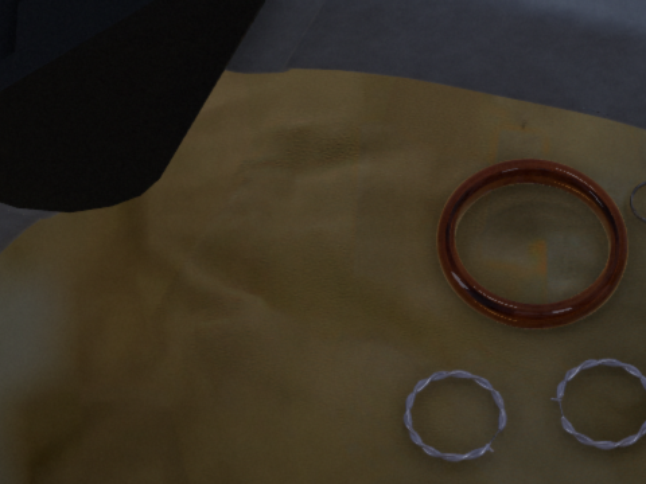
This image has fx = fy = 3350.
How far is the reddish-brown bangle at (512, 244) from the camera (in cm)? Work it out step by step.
True size ≈ 7.5 cm
Edge pixels: (436, 244), (628, 244)
Size in pixels = 628 - 436 = 192 px
Distance = focal length * true size / size in pixels = 3350 * 7.5 / 192 = 130.9 cm
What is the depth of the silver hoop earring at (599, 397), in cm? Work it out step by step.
True size ≈ 3.8 cm
Edge pixels: (570, 368), (639, 436)
Size in pixels = sqrt((639 - 570)^2 + (436 - 368)^2) = 97 px
Distance = focal length * true size / size in pixels = 3350 * 3.8 / 97 = 131.2 cm
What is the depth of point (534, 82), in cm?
93.0
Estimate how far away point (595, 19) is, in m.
0.906
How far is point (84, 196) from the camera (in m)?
0.943
